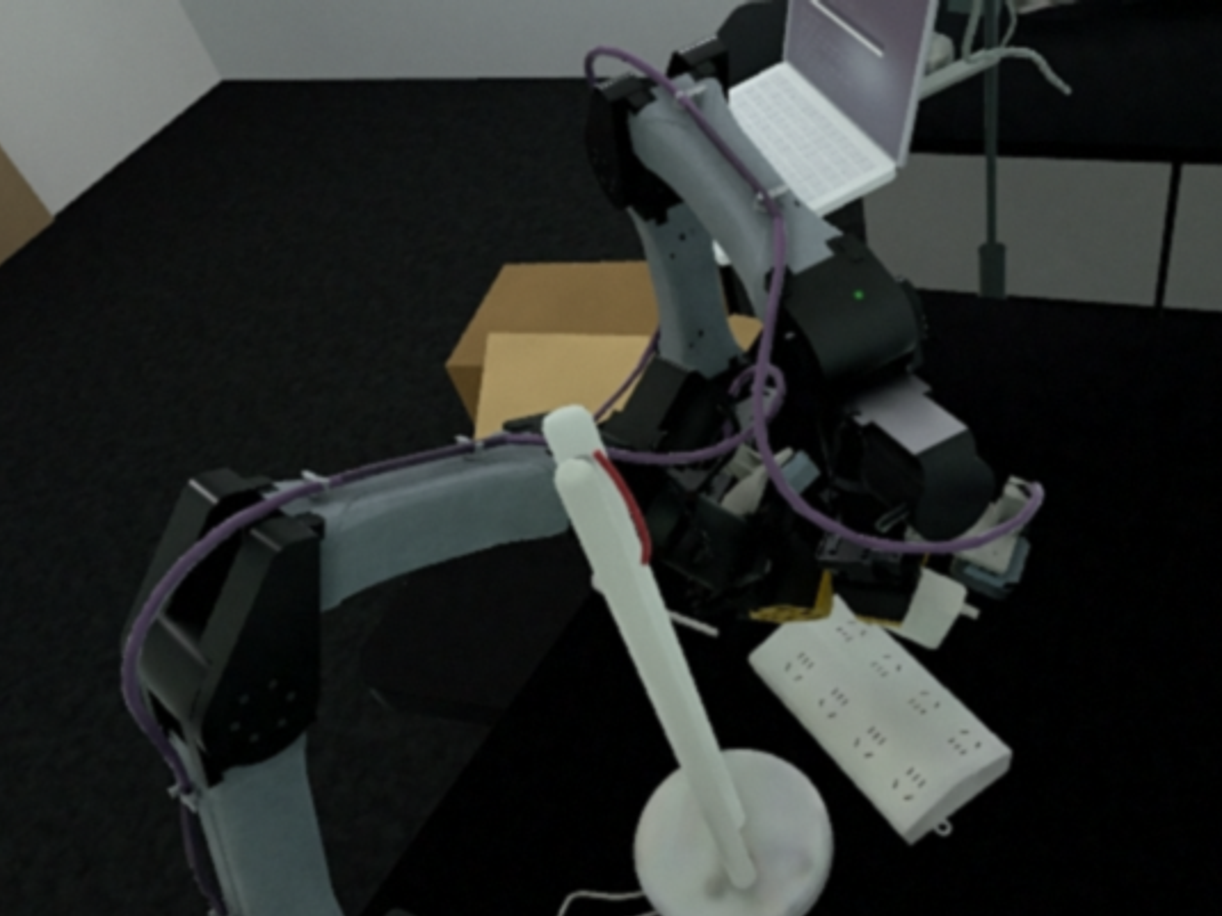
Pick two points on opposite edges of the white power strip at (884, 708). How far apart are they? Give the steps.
Real size ≈ 10.6 cm
Endpoints: (833, 760), (924, 669)
Size in the image = √((924 - 833)² + (760 - 669)²) = 129 px
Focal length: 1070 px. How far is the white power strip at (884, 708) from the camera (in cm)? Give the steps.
Distance from the camera = focal length · real size / size in the image = 1070 · 10.6 / 129 = 87.9 cm
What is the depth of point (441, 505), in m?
0.598
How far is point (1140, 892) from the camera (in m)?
0.742
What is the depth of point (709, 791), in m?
0.678
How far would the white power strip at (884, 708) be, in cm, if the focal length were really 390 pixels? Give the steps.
Distance from the camera = focal length · real size / size in the image = 390 · 10.6 / 129 = 32.0 cm
